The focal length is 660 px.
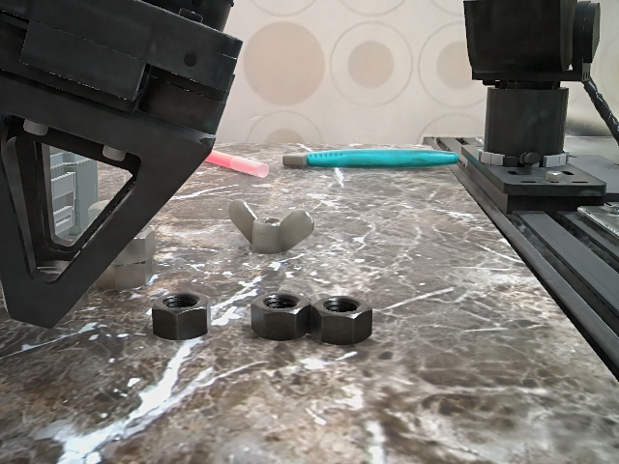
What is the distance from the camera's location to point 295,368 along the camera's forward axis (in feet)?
0.734

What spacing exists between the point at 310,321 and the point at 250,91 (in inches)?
25.48

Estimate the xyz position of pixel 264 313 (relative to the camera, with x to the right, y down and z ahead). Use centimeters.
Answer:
(-1.7, 3.0, 24.2)

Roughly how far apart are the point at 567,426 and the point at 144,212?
0.135 m

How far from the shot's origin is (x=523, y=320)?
0.265 m

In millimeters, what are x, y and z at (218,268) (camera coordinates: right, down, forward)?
(-45, 18, 328)

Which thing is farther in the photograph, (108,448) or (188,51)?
(108,448)

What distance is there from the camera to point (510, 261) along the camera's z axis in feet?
1.115

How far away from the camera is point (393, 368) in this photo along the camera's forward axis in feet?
0.734

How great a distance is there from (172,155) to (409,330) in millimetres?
125

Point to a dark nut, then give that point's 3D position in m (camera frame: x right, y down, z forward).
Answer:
(179,318), at (-0.048, 0.032, 0.242)

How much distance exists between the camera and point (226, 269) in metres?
0.327

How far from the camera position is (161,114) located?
173 mm

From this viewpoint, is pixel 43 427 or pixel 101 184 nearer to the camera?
pixel 43 427

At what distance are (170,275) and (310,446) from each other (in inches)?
6.24

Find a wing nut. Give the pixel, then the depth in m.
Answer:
(262, 238), 0.349 m

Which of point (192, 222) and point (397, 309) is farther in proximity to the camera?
point (192, 222)

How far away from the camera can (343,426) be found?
0.620 feet

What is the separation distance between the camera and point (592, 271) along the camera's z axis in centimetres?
32.9
